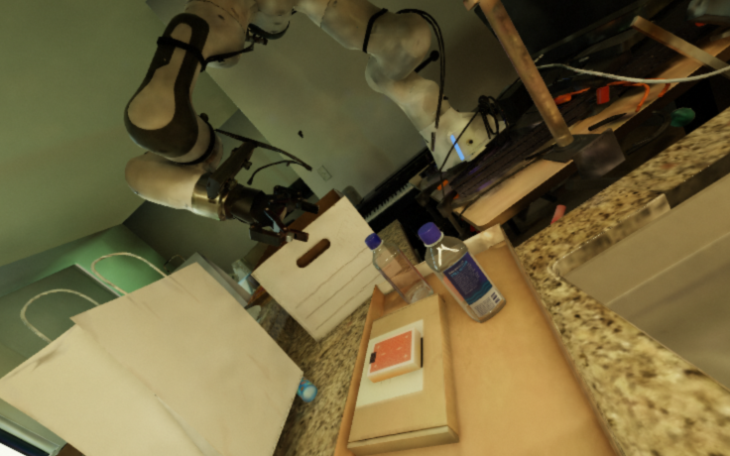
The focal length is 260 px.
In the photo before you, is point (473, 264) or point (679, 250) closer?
point (473, 264)

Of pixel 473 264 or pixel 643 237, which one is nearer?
pixel 473 264

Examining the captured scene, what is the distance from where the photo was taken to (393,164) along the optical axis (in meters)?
2.203

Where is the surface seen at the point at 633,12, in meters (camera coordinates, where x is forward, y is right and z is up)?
(0.531, 0.552, 0.444)

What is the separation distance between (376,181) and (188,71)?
1864mm

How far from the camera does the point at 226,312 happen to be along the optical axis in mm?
518

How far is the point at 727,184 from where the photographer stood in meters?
0.385

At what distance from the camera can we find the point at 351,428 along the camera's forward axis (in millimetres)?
386

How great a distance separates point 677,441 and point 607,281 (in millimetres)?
288

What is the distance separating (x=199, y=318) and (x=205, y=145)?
31.5cm

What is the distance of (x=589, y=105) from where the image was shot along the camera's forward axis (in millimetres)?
544

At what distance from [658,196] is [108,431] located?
2.771ft

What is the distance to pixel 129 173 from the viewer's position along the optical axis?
466mm

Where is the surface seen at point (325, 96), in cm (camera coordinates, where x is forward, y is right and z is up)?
(202.2, -30.4, 102.2)

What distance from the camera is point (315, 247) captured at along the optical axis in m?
0.667

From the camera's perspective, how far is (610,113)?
52.5cm

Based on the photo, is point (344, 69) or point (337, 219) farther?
point (344, 69)
